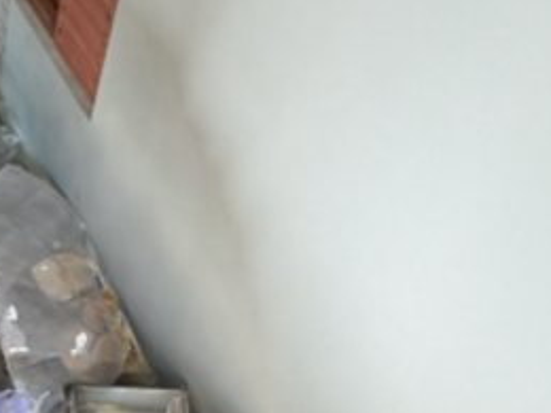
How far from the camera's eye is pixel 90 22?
2147 millimetres

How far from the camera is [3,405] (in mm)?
1821

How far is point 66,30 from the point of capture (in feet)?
7.433

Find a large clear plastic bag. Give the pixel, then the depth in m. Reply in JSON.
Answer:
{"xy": [54, 322], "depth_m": 2.033}

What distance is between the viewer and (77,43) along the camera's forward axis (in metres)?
2.225
